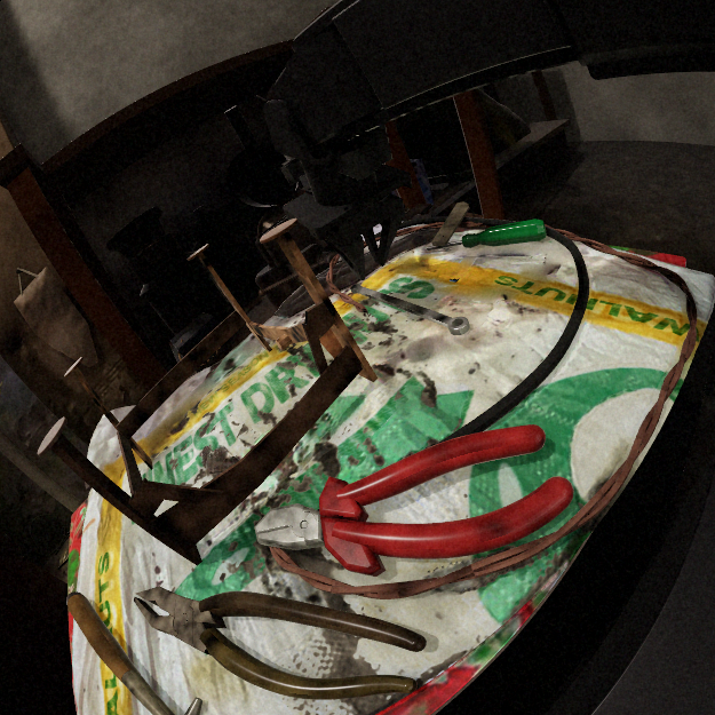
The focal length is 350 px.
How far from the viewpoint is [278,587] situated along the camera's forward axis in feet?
0.581

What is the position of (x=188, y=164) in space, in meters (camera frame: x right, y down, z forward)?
(-0.551, -0.630, 0.926)

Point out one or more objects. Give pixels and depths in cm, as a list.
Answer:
- brown twisted wire [478, 569]: 13.5 cm
- red handled pliers [483, 533]: 13.9 cm
- silver spanner [453, 324]: 28.8 cm
- olive handled pliers [200, 621]: 15.7 cm

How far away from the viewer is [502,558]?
0.439 ft

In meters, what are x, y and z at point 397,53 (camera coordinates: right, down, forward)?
(0.019, -0.144, 0.121)

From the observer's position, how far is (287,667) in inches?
5.25

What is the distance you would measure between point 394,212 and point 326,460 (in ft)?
0.698

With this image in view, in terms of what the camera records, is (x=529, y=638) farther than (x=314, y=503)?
Yes

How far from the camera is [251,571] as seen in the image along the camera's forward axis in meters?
0.192

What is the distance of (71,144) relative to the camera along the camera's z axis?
1.474 ft

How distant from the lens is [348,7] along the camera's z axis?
11.0cm

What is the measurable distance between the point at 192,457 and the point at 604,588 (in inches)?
21.04

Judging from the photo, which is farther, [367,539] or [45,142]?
[45,142]

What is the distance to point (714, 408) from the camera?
1.227 feet

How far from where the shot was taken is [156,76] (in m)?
0.748

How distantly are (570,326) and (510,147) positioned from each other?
1.327 metres

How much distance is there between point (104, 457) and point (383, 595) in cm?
44.6

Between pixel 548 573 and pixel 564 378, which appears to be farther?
pixel 564 378
